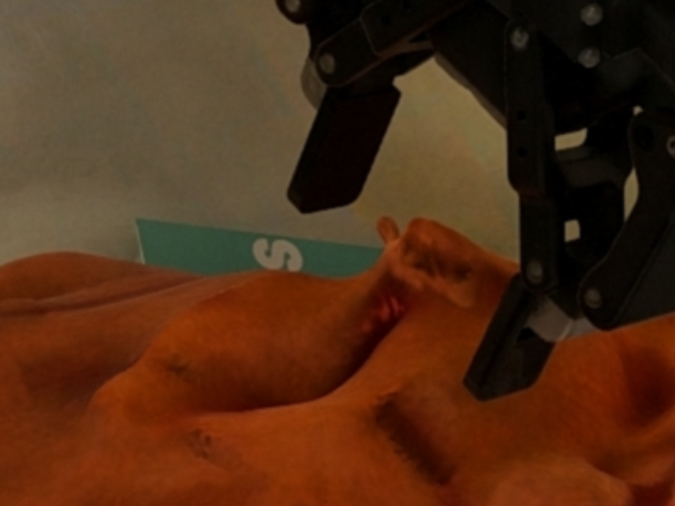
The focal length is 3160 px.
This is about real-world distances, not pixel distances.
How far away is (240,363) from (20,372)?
6.0 centimetres

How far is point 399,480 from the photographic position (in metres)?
0.828

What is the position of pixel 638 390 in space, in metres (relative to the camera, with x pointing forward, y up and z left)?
(0.868, -0.038, -0.083)

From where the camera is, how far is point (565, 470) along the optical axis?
82.7cm

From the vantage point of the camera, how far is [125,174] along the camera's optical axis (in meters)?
1.120

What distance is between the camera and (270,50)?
1.176 metres

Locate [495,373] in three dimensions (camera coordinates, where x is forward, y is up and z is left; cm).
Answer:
(78.1, -3.0, -3.9)

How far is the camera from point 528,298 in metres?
0.768

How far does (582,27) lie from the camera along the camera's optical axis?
2.030ft

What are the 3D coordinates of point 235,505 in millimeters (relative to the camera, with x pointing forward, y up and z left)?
(814, -65, 26)

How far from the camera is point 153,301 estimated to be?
877mm

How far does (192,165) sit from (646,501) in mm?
346

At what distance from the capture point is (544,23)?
63.0cm

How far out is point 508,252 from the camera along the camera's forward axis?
113.1cm
